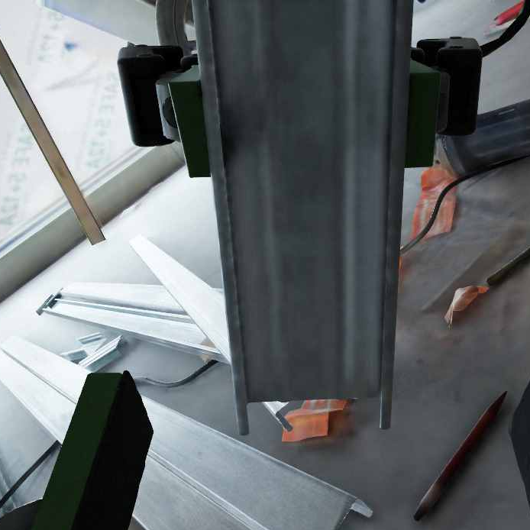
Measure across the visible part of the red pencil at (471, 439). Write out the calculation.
Physical size ≈ 10.4 cm
Endpoints: (415, 519), (506, 391)
Apparent size = √((506 - 415)² + (519 - 391)²) = 157 px
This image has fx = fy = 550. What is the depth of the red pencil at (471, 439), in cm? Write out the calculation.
Depth = focal length · physical size / apparent size = 550 · 10.4 / 157 = 36.4 cm
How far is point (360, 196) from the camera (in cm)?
15.7
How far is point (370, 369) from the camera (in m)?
0.184
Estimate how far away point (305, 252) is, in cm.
16.4
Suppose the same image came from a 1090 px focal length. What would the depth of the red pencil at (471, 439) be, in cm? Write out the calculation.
Depth = focal length · physical size / apparent size = 1090 · 10.4 / 157 = 72.2 cm
